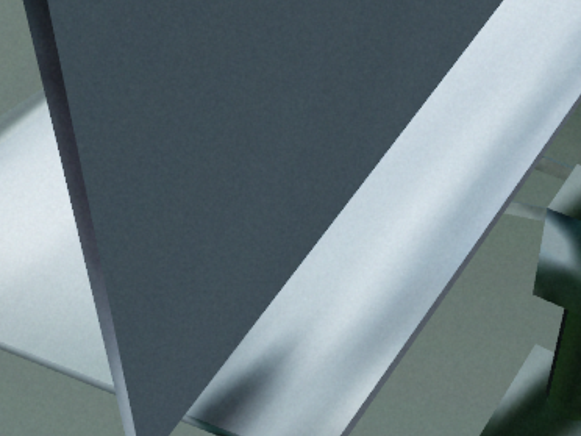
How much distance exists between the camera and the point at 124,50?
4.55 inches

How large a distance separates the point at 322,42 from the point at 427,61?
5.27 inches

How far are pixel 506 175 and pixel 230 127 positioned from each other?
9.34 inches

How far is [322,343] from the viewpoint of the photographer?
0.317 m

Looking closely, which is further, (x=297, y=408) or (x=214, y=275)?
(x=297, y=408)

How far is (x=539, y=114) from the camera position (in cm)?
40.1

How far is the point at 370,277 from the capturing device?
33.8 centimetres

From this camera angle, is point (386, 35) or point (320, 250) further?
point (320, 250)

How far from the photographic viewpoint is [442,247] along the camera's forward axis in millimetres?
346

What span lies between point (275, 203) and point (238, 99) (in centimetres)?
6.7

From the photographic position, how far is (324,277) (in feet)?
1.118

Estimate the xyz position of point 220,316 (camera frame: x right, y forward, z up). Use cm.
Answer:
(-2.1, 23.6, -3.0)

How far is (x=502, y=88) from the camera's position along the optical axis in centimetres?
42.0

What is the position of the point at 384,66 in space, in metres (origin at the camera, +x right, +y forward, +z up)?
(0.032, 0.258, 0.050)

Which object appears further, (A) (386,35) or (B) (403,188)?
(B) (403,188)

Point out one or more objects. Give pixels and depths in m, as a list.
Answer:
- panel [245, 102]: 0.167 m

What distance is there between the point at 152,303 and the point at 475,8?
9.27 inches

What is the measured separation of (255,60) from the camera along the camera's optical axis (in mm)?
160
